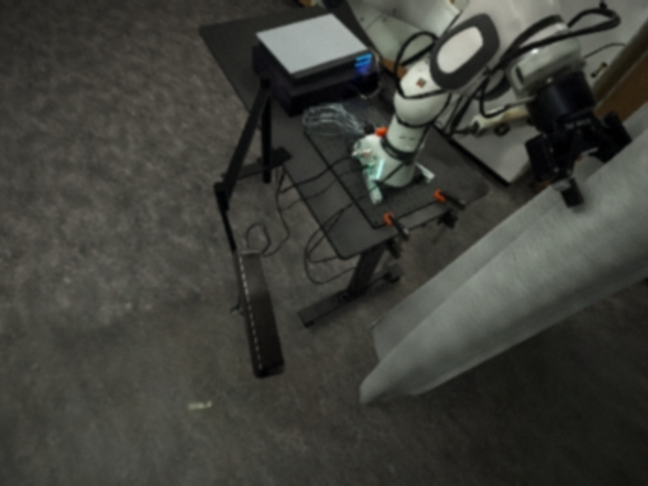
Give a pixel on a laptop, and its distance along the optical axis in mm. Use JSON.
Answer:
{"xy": [325, 37], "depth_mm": 1402}

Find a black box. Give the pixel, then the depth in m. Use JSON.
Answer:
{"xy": [299, 99], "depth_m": 1.311}

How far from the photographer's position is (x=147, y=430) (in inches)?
61.39

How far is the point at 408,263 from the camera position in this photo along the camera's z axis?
2.12 m

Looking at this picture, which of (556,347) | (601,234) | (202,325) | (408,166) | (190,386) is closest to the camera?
(601,234)

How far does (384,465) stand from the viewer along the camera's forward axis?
159.7cm

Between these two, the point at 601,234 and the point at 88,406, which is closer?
the point at 601,234

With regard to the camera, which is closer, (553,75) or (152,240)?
(553,75)

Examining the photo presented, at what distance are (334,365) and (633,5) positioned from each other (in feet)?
6.40

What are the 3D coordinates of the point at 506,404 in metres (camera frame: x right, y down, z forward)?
(0.851, 0.755, 1.785)

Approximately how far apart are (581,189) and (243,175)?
1899mm

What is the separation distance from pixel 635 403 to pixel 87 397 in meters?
2.53

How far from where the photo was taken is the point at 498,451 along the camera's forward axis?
1677 mm

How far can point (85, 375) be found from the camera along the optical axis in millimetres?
1637

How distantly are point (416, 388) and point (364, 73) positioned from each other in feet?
3.68

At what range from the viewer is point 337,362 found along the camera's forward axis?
1795mm

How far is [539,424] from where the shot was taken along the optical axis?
1.76 metres

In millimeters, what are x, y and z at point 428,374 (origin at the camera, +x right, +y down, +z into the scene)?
(305, 383, 1110)

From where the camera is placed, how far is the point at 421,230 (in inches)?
88.50
